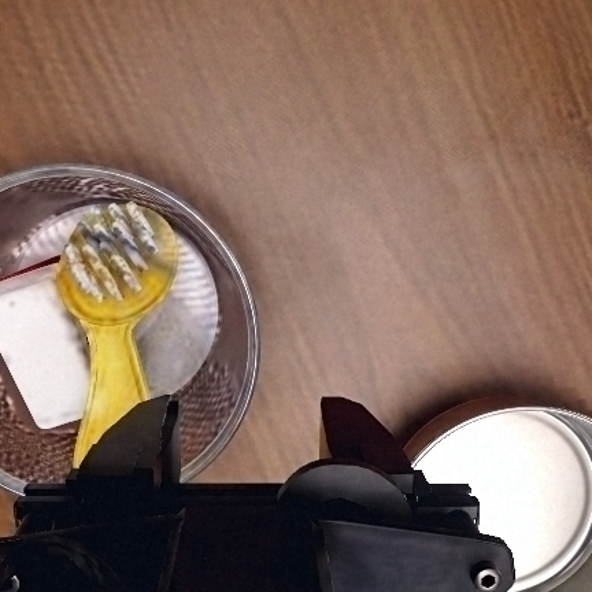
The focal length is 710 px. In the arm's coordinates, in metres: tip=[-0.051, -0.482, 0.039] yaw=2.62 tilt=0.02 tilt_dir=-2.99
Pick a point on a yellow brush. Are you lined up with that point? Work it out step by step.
Yellow brush: pixel (114, 284)
Going straight down, the gripper lands at: (249, 404)
Gap right in the picture: about -0.047 m
Gap up in the picture: about 0.034 m
Picture right, in the arm's axes = (cos(yaw), sin(yaw)) = (cos(2.62), sin(2.62)) = (-0.867, 0.498)
Picture up, in the arm's axes = (-sin(yaw), cos(yaw)) = (-0.498, -0.867)
Move = gap right * picture right + gap up * picture up = -0.047 * (-0.867, 0.498) + 0.034 * (-0.498, -0.867) = (0.024, -0.053) m
New position = tip + move = (-0.051, -0.482) + (0.024, -0.053) = (-0.027, -0.535) m
Distance to move = sqrt(0.024^2 + (-0.053)^2) = 0.058 m
Lined up (within 0.02 m)? 0.058 >= 0.02, so no
